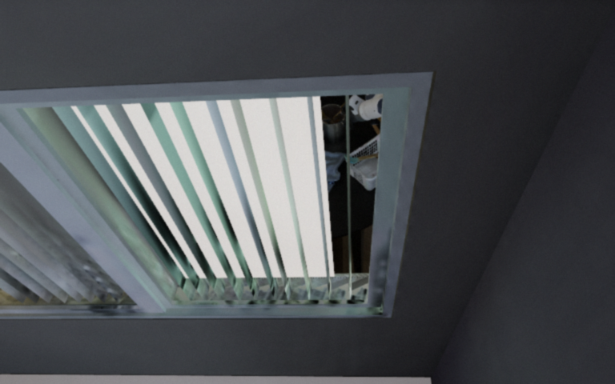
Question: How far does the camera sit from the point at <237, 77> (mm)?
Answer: From where the picture was taken, the point at <237, 77> is about 898 millimetres away.

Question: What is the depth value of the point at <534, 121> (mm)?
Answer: The camera is separated from the point at <534, 121> by 973 millimetres.

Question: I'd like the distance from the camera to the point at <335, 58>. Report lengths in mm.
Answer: The depth at the point at <335, 58> is 857 millimetres.

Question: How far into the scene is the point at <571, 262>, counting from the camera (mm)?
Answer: The point at <571, 262> is at a depth of 931 millimetres.

